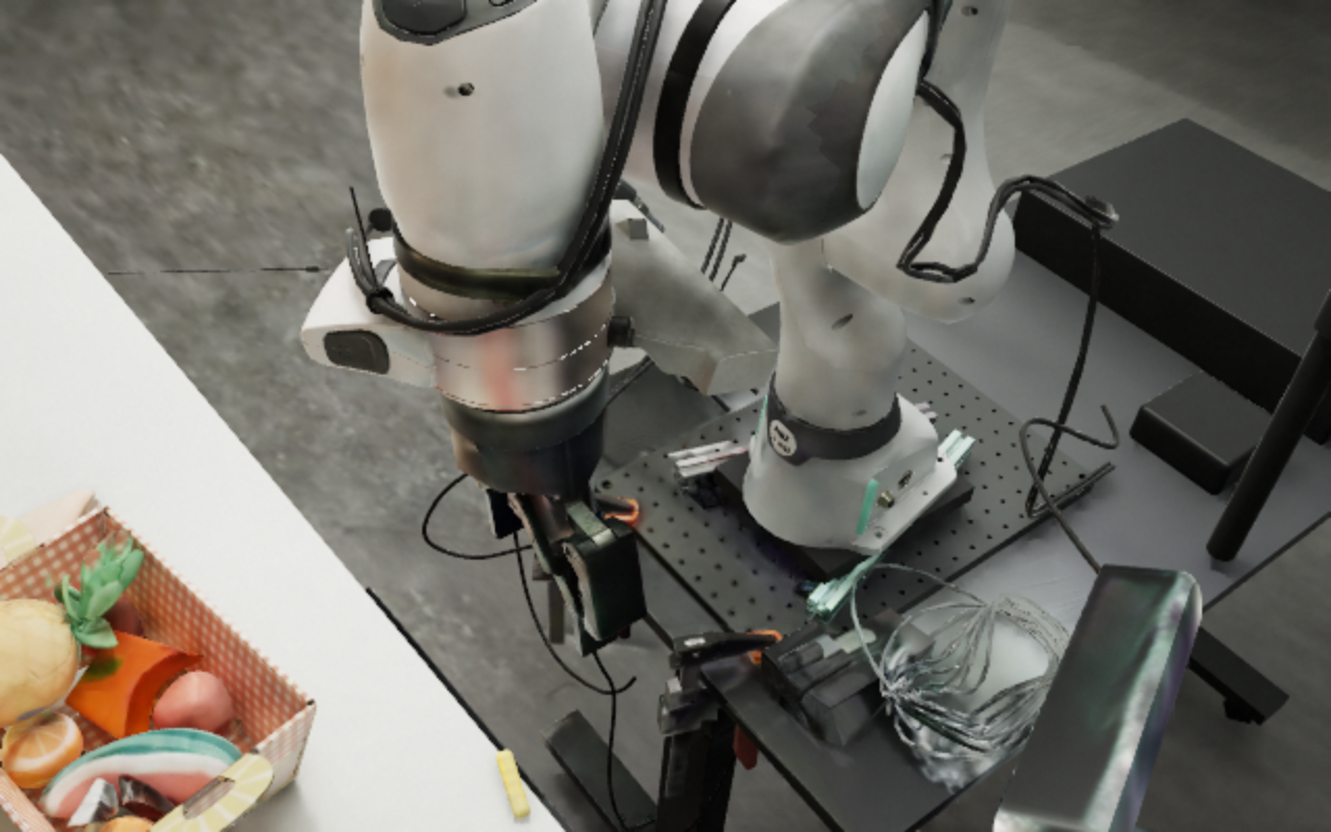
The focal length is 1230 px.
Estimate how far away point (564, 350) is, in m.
0.496
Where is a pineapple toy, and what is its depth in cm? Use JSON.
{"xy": [34, 637], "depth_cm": 85.5}
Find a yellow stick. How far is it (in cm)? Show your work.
Location: (510, 785)
Endpoints: (502, 751), (524, 817)
Size in pixels = sqrt((524 - 502)**2 + (817 - 751)**2) = 70 px
Actual size ~ 5.4 cm
Depth = focal length * actual size / size in pixels = 1230 * 5.4 / 70 = 94.9 cm
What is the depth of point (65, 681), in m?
0.867
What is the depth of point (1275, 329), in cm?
142.0
